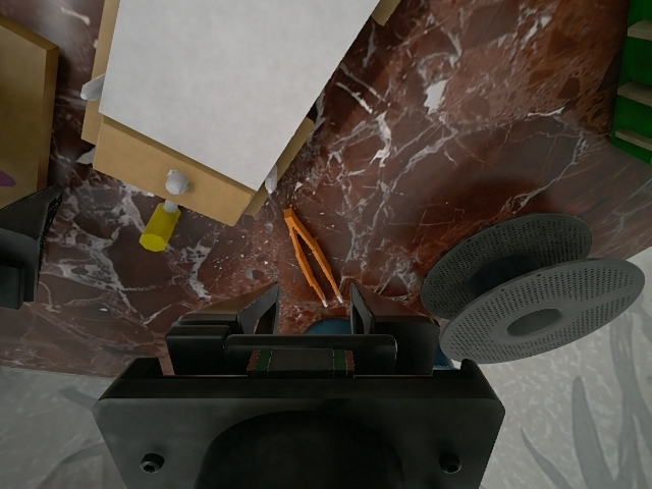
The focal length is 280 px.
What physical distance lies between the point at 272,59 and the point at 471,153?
180mm

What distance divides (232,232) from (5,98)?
0.16 metres

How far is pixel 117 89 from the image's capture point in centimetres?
11.8

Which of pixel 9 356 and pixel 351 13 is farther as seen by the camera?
pixel 9 356

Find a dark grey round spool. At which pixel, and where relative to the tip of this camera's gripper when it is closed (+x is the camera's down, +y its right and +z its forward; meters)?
(504, 291), offset (0.014, 0.167, 0.082)

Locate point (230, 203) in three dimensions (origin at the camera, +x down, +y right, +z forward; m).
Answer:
(-0.024, -0.055, 0.162)

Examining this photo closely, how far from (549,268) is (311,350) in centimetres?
24.7

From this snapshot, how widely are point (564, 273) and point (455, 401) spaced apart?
24.7cm

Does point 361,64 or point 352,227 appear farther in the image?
point 352,227

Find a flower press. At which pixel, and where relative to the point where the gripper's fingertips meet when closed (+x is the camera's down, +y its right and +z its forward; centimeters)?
[128,163], offset (-6.8, -9.1, -3.2)

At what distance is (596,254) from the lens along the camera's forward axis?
342 millimetres

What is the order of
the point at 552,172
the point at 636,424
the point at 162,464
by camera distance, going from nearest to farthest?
the point at 162,464, the point at 552,172, the point at 636,424

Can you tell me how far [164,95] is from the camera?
0.12 meters

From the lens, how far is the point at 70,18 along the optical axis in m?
0.15

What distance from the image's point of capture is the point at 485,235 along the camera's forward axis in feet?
0.97

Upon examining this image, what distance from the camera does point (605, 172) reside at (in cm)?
25.8

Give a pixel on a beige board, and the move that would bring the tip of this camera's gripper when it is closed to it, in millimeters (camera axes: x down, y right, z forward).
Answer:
[637, 88], offset (-132, 214, 16)

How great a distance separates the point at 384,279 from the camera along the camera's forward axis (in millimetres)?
334

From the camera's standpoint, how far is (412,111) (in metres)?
0.20

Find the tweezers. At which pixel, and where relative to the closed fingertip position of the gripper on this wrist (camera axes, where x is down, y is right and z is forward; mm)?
(291, 220), offset (-48, -22, 67)

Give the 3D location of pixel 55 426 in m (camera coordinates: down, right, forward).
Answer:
(0.276, -0.411, 0.430)
